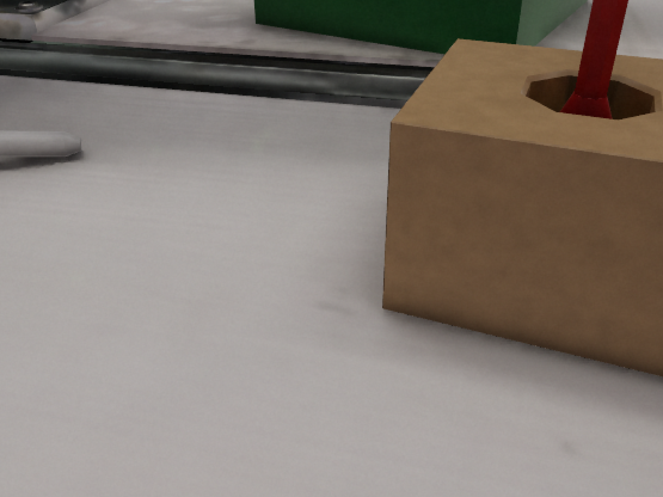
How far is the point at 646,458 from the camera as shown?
4.30 inches

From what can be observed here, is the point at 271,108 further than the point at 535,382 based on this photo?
Yes

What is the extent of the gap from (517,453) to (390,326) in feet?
0.123

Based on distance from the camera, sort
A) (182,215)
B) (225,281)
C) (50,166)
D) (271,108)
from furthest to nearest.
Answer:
(271,108) > (50,166) > (182,215) > (225,281)

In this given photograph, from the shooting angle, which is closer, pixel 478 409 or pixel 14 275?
pixel 478 409

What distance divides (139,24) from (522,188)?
0.860 ft

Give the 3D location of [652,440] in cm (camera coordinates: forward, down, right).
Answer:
(11.2, 3.3, 5.5)

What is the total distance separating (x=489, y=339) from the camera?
133 mm

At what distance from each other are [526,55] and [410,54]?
13.2 cm

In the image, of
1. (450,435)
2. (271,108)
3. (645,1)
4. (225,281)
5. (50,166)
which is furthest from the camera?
(645,1)

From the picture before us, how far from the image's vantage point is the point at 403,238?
0.129 meters

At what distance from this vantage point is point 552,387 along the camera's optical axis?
0.401 feet

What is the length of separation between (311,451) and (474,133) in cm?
6.2

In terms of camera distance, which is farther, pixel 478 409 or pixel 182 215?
pixel 182 215

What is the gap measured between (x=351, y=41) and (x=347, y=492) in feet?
0.750

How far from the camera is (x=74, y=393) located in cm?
12.2

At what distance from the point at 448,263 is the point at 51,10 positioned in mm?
279

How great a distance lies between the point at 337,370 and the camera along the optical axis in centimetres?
12.6

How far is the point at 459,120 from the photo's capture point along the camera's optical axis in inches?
4.58

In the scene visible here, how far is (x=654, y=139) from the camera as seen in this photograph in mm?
109

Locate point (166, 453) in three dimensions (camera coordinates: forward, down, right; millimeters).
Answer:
(111, 35, -28)

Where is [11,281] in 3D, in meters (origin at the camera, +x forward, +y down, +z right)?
(0.151, 0.008, -0.075)

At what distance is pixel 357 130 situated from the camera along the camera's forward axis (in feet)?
0.725
